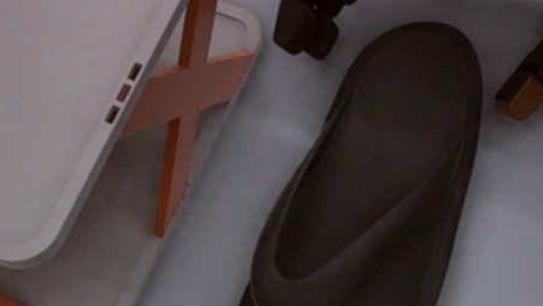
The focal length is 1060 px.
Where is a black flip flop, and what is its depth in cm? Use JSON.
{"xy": [334, 270], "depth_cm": 61.7}
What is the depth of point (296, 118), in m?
0.723
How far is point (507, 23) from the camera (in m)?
0.739
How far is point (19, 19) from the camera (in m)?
0.561
